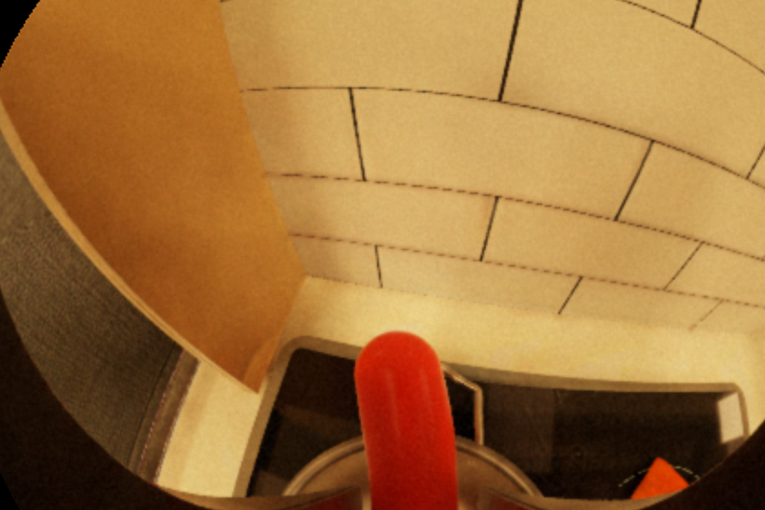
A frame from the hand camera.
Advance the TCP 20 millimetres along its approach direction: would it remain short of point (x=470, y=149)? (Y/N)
Y.

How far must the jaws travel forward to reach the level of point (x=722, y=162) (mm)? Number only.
9

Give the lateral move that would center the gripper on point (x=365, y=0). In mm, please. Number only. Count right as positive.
-15

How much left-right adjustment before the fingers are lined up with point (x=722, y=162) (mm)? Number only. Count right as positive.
+108

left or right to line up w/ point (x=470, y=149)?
right

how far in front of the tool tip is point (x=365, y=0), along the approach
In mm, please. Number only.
6

